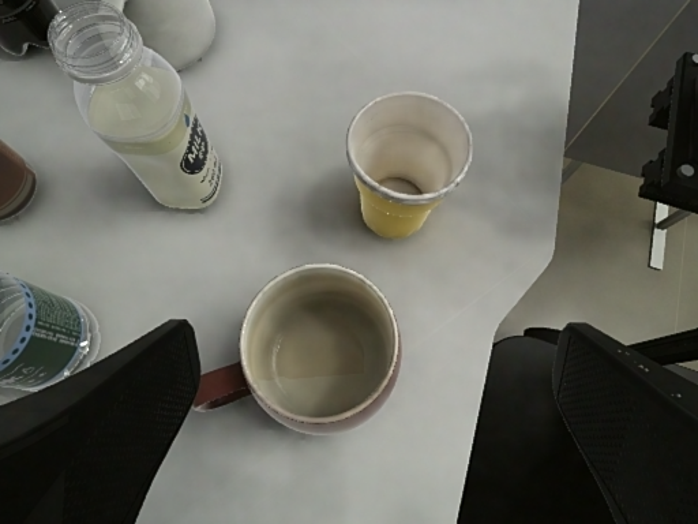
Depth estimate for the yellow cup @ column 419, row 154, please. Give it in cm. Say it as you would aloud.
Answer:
Thirty centimetres
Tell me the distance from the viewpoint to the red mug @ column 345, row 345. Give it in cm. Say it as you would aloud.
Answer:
Thirty centimetres
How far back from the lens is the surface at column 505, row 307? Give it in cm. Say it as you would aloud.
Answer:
Thirty-one centimetres
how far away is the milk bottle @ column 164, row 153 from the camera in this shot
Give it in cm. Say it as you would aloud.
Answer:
Twenty-six centimetres
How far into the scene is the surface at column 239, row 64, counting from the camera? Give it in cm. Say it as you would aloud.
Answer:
Thirty-eight centimetres
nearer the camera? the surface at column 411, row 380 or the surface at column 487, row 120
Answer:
The surface at column 411, row 380
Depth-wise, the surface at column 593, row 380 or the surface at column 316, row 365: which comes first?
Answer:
The surface at column 593, row 380
